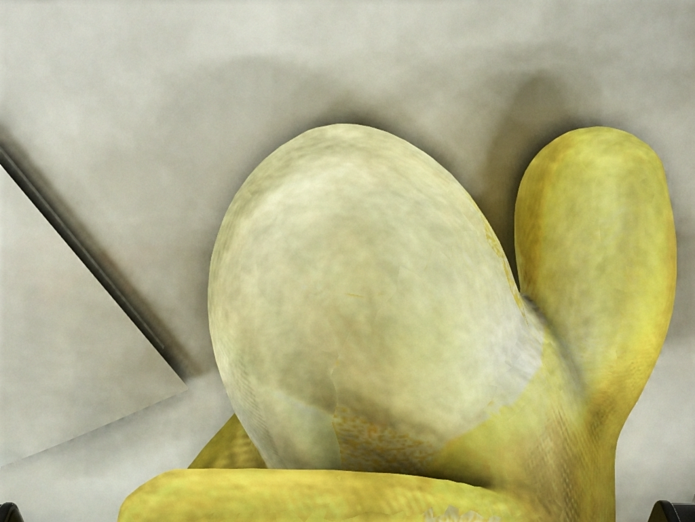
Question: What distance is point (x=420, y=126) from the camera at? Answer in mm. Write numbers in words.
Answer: one hundred nineteen millimetres

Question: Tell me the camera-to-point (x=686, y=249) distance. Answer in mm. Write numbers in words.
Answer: one hundred thirty-six millimetres

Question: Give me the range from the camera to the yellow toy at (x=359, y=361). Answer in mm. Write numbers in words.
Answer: eighty-eight millimetres

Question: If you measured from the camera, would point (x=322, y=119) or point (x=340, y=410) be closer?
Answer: point (x=340, y=410)

